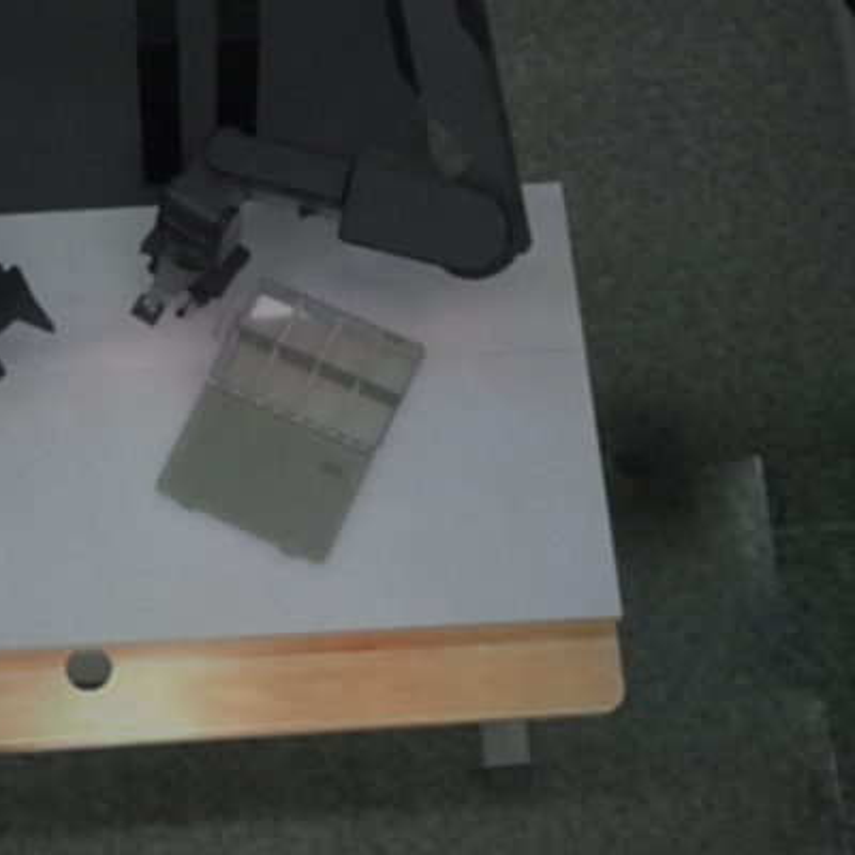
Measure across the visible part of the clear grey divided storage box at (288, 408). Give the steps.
Real size ≈ 26.7 cm
Edges: (235, 527), (334, 308)
Size in pixels = √((334 − 235)² + (527 − 308)²) = 240 px
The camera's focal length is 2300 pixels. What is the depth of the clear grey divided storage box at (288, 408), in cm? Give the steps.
Distance = focal length × real size / size in pixels = 2300 × 26.7 / 240 = 255.9 cm
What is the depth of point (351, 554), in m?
2.410
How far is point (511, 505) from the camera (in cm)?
242.7
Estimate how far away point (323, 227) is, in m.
2.551
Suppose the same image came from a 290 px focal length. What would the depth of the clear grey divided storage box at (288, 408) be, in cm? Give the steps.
Distance = focal length × real size / size in pixels = 290 × 26.7 / 240 = 32.3 cm
